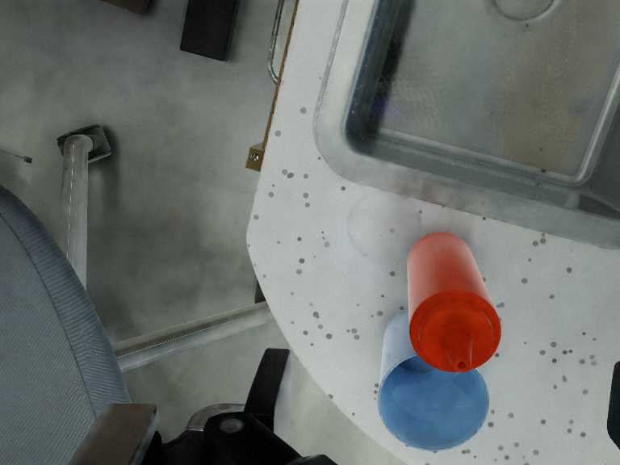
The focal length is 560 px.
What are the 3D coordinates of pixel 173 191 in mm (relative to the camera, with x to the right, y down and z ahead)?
(-215, -64, 887)

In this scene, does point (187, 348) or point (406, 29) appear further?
point (187, 348)

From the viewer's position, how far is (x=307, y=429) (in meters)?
0.963

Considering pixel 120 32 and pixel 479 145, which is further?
pixel 120 32

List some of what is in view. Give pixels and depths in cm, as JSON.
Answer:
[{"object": "red sauce bottle", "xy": [455, 312], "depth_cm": 20.9}]

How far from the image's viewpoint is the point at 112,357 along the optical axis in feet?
1.577

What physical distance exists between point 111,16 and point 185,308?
46.4 cm

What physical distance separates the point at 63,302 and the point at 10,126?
557 mm

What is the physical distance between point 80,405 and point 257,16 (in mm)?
585

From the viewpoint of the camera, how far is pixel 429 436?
261 millimetres

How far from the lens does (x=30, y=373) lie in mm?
461

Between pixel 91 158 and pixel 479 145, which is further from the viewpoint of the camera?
pixel 91 158

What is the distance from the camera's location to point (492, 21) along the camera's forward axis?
1.095ft

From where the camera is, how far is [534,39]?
33.4 cm

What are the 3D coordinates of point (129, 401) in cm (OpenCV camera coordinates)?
(-15.7, 14.7, 49.1)

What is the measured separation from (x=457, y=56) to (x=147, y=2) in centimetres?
61.9

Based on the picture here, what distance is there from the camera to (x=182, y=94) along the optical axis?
850 millimetres

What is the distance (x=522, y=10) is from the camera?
0.332 meters
